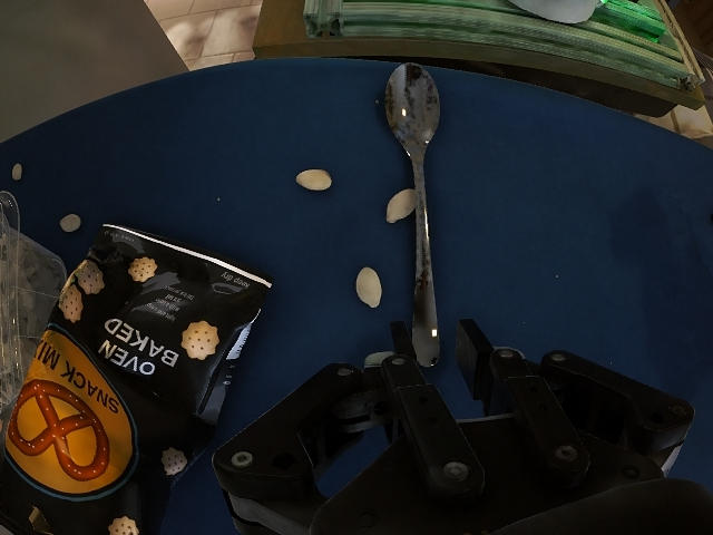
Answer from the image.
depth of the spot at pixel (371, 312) 18.5 centimetres
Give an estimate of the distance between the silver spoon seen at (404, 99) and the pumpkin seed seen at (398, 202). 6.8 centimetres
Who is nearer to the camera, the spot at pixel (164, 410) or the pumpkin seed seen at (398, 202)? the spot at pixel (164, 410)
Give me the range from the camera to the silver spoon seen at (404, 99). 20.6 centimetres
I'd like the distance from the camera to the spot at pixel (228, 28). 127.2 centimetres
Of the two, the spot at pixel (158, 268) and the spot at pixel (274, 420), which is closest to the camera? the spot at pixel (274, 420)
